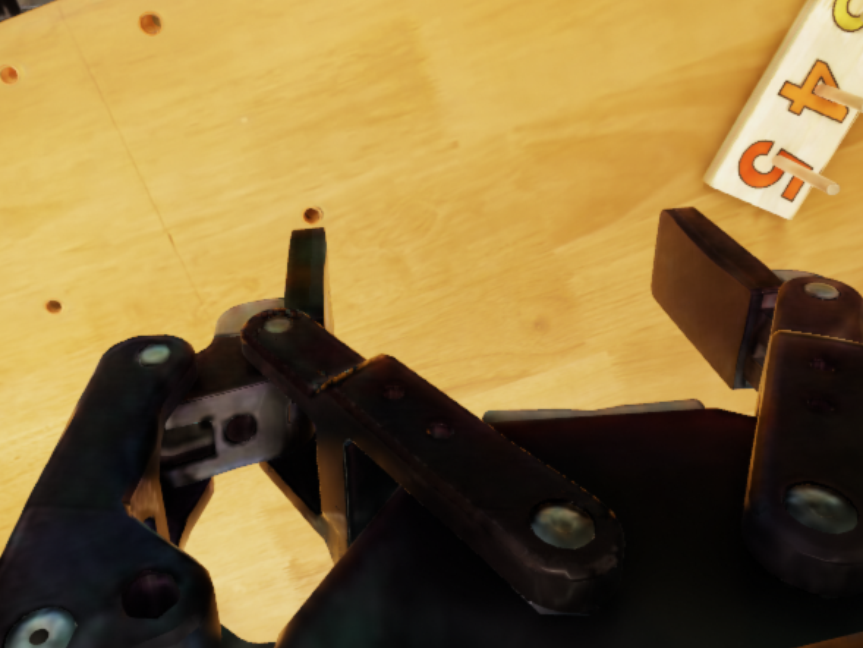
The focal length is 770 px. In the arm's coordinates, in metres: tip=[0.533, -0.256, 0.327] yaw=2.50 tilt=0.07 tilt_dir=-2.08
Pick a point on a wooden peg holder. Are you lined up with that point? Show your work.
Wooden peg holder: at (812, 53)
Going straight down, the gripper lands at: (395, 79)
Gap right in the image ≈ 0.216 m
Gap up in the image ≈ 0.004 m
Image right, in the arm's axes = (cos(yaw), sin(yaw)) = (cos(2.50), sin(2.50)) = (-0.801, 0.598)
Image up, in the arm's axes = (-sin(yaw), cos(yaw)) = (-0.598, -0.801)
Move = gap right * image right + gap up * image up = 0.216 * (-0.801, 0.598) + 0.004 * (-0.598, -0.801) = (-0.175, 0.126) m
Target = tip + move = (0.533, -0.256) + (-0.175, 0.126) = (0.358, -0.130) m
Length of the move = sqrt((-0.175)^2 + 0.126^2) = 0.216 m
Lined up (within 0.02 m)? 0.216 >= 0.02, so no
